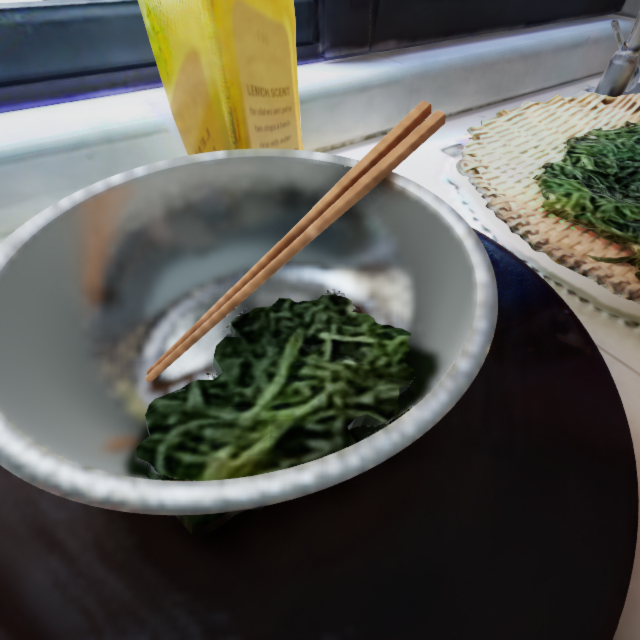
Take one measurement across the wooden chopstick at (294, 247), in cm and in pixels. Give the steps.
Actual size ~ 22.2 cm
Endpoints: (147, 381), (444, 113)
Apparent size = sqrt((444 - 147)**2 + (381 - 113)**2) = 400 px
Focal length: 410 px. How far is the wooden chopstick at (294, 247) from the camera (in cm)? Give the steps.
Depth = focal length * actual size / apparent size = 410 * 22.2 / 400 = 22.8 cm
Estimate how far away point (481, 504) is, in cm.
17.3
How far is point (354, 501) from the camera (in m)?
0.171
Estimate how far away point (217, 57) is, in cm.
28.2
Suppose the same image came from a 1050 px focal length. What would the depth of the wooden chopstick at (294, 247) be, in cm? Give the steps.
Depth = focal length * actual size / apparent size = 1050 * 22.2 / 400 = 58.3 cm
